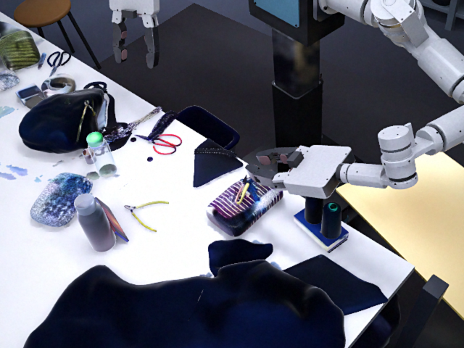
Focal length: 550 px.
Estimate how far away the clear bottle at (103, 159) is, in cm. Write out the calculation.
Real span ~ 6.5 cm
Opposite edges: (94, 163), (113, 156)
Apparent span = sqrt((113 - 94)**2 + (163 - 156)**2) = 20 px
Distance = focal length * real span / apparent span = 550 * 6.5 / 20 = 178.8 cm
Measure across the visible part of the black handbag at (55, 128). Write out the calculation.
Real span ~ 37.7 cm
Opposite edges: (25, 145), (113, 98)
Apparent span = sqrt((113 - 25)**2 + (145 - 98)**2) = 100 px
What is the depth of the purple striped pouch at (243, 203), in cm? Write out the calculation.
Real span ~ 13.4 cm
Opposite edges: (229, 187), (258, 219)
Apparent span = sqrt((258 - 229)**2 + (219 - 187)**2) = 43 px
Distance = focal length * real span / apparent span = 550 * 13.4 / 43 = 171.4 cm
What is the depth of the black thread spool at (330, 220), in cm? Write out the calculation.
Real span ~ 5.3 cm
Opposite edges: (321, 220), (341, 220)
Apparent span = 341 - 321 = 20 px
Distance = focal length * real span / apparent span = 550 * 5.3 / 20 = 145.8 cm
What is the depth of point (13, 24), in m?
2.579
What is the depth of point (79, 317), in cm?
148.0
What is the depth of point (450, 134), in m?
1.207
